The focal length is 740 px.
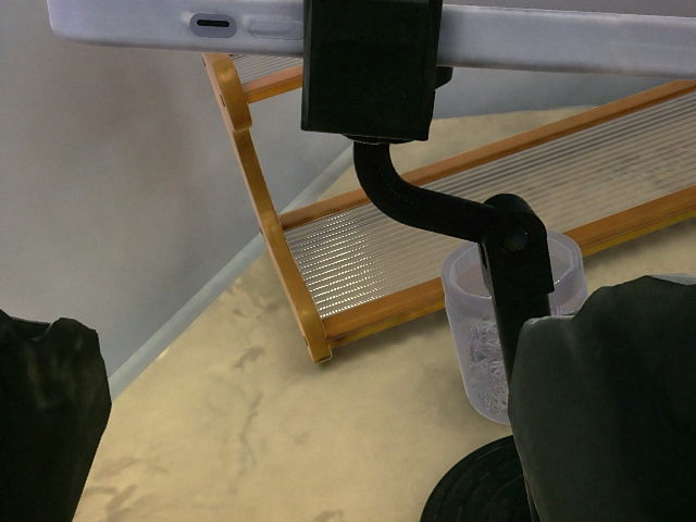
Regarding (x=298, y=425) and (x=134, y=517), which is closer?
(x=134, y=517)

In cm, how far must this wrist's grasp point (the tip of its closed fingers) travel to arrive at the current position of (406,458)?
28.9

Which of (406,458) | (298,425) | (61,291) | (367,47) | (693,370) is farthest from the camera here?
(61,291)

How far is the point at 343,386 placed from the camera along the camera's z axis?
0.41 metres

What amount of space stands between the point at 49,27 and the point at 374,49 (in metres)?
0.40

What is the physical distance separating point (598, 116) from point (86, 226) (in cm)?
40.3

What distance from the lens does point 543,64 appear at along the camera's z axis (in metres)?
0.14

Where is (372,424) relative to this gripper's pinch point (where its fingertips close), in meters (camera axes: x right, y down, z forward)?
(0.014, 0.081, 0.300)

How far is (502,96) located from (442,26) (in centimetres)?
68.0

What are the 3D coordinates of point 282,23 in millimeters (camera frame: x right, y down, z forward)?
(-13, -47, 144)

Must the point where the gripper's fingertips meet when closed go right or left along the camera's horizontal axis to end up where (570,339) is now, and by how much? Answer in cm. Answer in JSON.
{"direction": "right", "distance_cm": 2.1}

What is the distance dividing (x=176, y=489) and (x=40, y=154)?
22.9 centimetres

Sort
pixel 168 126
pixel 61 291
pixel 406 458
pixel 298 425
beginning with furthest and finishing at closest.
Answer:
pixel 168 126 → pixel 61 291 → pixel 298 425 → pixel 406 458

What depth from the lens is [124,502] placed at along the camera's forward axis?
0.37 metres

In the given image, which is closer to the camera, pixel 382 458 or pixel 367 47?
pixel 367 47

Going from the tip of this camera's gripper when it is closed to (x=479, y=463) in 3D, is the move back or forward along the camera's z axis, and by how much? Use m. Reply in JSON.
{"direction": "forward", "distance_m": 0.233}

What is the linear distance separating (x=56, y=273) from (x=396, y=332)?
0.725 feet

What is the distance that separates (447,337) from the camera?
0.43 meters

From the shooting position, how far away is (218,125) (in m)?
0.61

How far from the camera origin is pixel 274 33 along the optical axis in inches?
5.71

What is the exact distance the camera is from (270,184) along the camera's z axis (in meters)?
0.68

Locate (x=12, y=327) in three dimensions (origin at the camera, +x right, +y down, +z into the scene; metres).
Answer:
(-0.027, 0.005, 0.060)

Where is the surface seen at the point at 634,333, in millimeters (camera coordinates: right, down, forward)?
(20, 5, 53)

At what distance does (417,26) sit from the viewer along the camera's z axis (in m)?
0.14

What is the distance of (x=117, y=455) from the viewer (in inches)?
16.12

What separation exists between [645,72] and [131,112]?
1.456ft

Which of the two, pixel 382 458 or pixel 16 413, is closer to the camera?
pixel 16 413
